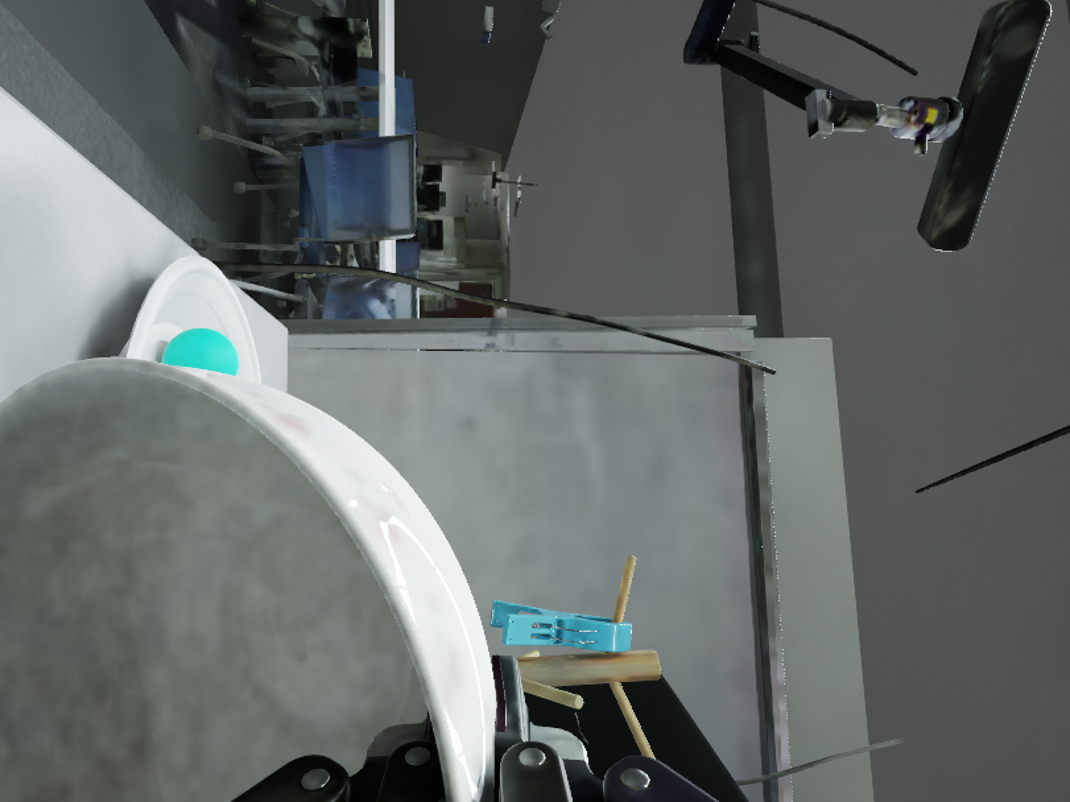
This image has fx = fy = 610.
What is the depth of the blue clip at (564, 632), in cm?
53.3
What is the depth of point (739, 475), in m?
1.305
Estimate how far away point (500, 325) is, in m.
1.255
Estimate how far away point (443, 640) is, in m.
0.116
